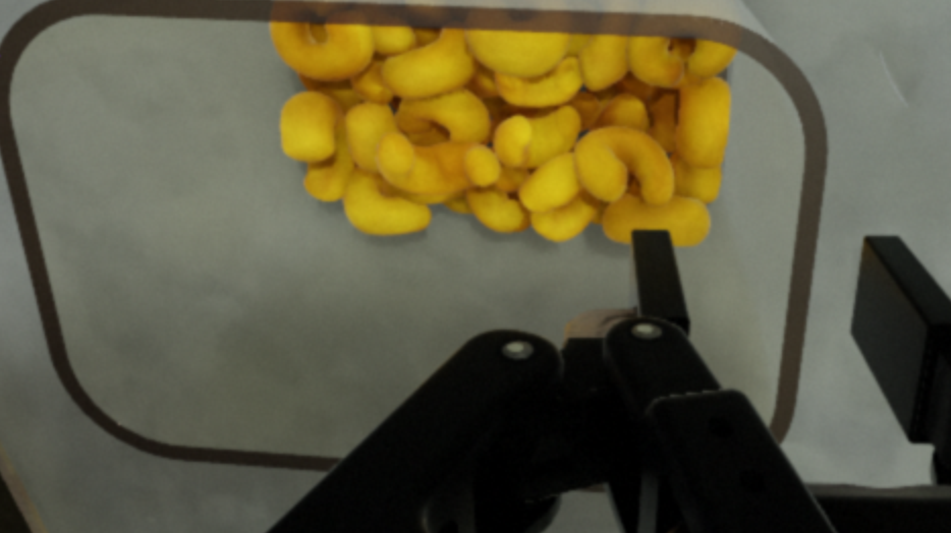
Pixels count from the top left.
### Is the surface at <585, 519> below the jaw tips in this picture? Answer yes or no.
yes

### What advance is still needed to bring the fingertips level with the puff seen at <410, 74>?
0.105 m

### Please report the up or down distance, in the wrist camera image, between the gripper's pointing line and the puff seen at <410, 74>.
up by 0.016 m

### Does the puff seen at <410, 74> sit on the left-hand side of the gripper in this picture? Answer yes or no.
yes

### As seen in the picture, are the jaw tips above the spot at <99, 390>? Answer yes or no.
yes

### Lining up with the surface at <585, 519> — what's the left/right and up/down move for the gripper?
left by 0.039 m; down by 0.194 m

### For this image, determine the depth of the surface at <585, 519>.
0.382 m

